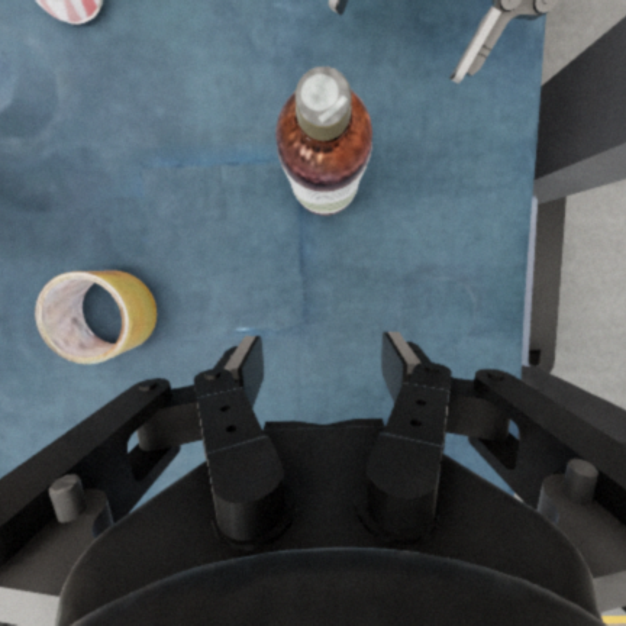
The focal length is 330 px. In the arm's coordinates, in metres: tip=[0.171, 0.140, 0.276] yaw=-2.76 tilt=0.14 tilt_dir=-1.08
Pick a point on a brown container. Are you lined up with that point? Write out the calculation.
Brown container: pixel (329, 189)
Spot straight below the gripper: (324, 302)
Gap right in the image ≈ 0.007 m
Gap up in the image ≈ 0.094 m
Image right, in the arm's axes = (cos(yaw), sin(yaw)) = (cos(-2.76), sin(-2.76)) = (-0.928, -0.372)
Image up, in the arm's axes = (-sin(yaw), cos(yaw)) = (0.372, -0.928)
Move = gap right × image right + gap up × image up = 0.007 × (-0.928, -0.372) + 0.094 × (0.372, -0.928) = (0.028, -0.090) m
Target = tip + move = (0.171, 0.140) + (0.028, -0.090) = (0.199, 0.050) m
Length of the move = √(0.028² + (-0.090)²) = 0.094 m
Lined up (within 0.02 m)? 0.094 ≥ 0.02, so no
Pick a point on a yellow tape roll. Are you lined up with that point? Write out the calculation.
Yellow tape roll: pixel (68, 291)
Spot straight below the gripper: (324, 302)
Gap right in the image ≈ -0.264 m
Gap up in the image ≈ 0.021 m
Image right, in the arm's axes = (cos(yaw), sin(yaw)) = (cos(-2.76), sin(-2.76)) = (-0.928, -0.372)
Image up, in the arm's axes = (-sin(yaw), cos(yaw)) = (0.372, -0.928)
Move = gap right × image right + gap up × image up = -0.264 × (-0.928, -0.372) + 0.021 × (0.372, -0.928) = (0.253, 0.079) m
Target = tip + move = (0.171, 0.140) + (0.253, 0.079) = (0.424, 0.219) m
Length of the move = √(0.253² + 0.079²) = 0.265 m
Lined up (within 0.02 m)? 0.265 ≥ 0.02, so no
